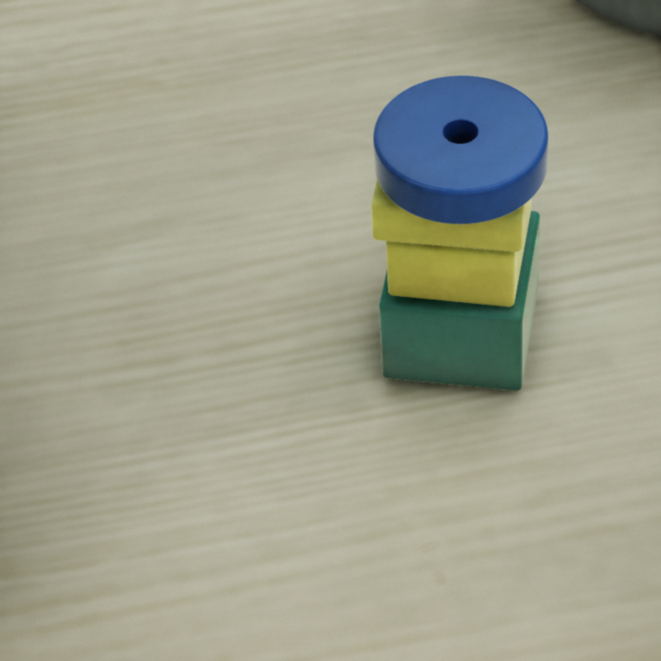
<question>Compare the depth of the blue ring at 454,173 and point 274,129. Which is farther?</question>
<answer>Point 274,129.</answer>
<question>Assess if point 274,187 is at a larger distance from the camera than point 177,588. (Y/N)</question>
<answer>Y.</answer>
<question>What distance separates the green block at 441,325 from the camera? Roughly is fine.</question>
<answer>Approx. 54 centimetres.</answer>
<question>Which one is less deep in the scene, point 648,478 or point 624,76?</question>
<answer>Point 648,478.</answer>
<question>Estimate the camera's range to point 284,347. Roughly is fine.</question>
<answer>Approx. 57 centimetres.</answer>
<question>Tell me the distance from the viewpoint to point 478,189. Roughly is fine.</question>
<answer>Approx. 51 centimetres.</answer>
